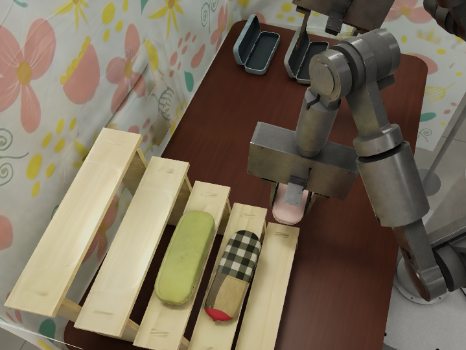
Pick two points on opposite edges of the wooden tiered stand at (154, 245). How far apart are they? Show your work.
Physical span ≈ 41.8 cm
Edges: (54, 215), (287, 285)
Apparent span = sqrt((287 - 54)^2 + (285 - 215)^2) = 243 px
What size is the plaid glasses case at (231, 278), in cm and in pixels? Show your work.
Physical span ≈ 16.4 cm
Edges: (215, 321), (251, 231)
Apparent span = sqrt((251 - 215)^2 + (321 - 231)^2) = 97 px
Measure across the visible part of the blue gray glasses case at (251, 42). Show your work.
Physical span ≈ 11.0 cm
Edges: (239, 36), (273, 54)
Apparent span = sqrt((273 - 239)^2 + (54 - 36)^2) = 38 px
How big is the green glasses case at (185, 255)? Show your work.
Physical span ≈ 16.0 cm
Edges: (168, 303), (201, 211)
Apparent span = sqrt((201 - 168)^2 + (303 - 211)^2) = 98 px
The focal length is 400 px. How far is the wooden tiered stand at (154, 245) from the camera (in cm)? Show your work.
Distance = focal length * physical span / apparent span = 400 * 41.8 / 243 = 68.8 cm
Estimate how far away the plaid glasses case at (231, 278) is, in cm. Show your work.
Distance = focal length * physical span / apparent span = 400 * 16.4 / 97 = 67.6 cm
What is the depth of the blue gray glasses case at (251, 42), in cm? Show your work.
Distance = focal length * physical span / apparent span = 400 * 11.0 / 38 = 115.8 cm
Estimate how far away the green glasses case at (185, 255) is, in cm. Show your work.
Distance = focal length * physical span / apparent span = 400 * 16.0 / 98 = 65.3 cm
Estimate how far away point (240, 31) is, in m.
1.232
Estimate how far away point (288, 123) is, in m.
1.055
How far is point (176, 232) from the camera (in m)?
0.669
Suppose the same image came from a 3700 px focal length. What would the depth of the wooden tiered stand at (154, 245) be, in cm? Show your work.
Distance = focal length * physical span / apparent span = 3700 * 41.8 / 243 = 636.5 cm
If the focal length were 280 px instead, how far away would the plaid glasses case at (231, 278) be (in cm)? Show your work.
Distance = focal length * physical span / apparent span = 280 * 16.4 / 97 = 47.3 cm
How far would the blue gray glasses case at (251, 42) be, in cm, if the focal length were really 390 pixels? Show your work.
Distance = focal length * physical span / apparent span = 390 * 11.0 / 38 = 112.9 cm
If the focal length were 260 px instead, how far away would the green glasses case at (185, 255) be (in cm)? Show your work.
Distance = focal length * physical span / apparent span = 260 * 16.0 / 98 = 42.4 cm
